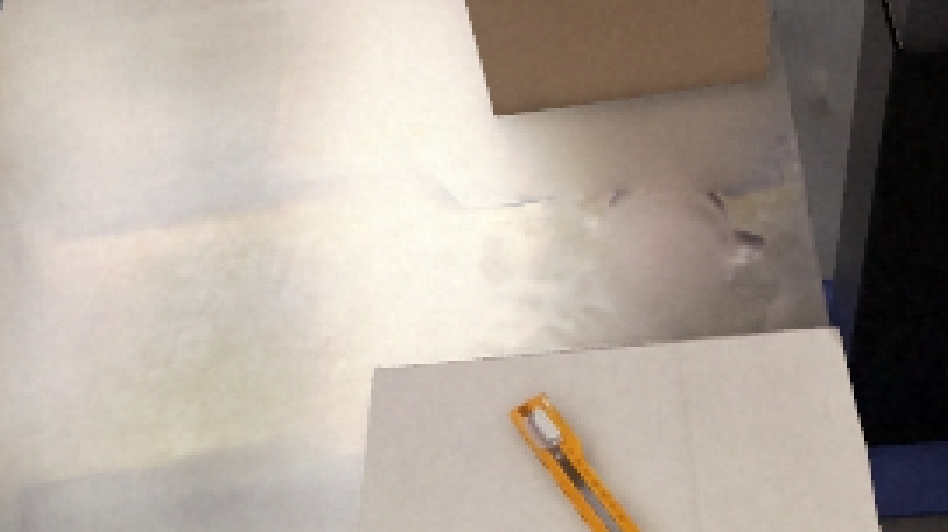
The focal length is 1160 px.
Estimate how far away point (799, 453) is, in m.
0.825
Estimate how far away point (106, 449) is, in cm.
90.5
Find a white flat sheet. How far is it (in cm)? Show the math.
Position in the image: (467, 502)
Opposite edges: (360, 510), (871, 474)
Apparent size = sqrt((871 - 360)^2 + (510 - 474)^2) = 512 px
True size: about 36.4 cm
Distance = focal length * true size / apparent size = 1160 * 36.4 / 512 = 82.5 cm
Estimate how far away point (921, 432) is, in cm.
170.8
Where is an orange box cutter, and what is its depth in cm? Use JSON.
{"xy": [557, 439], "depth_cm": 83.9}
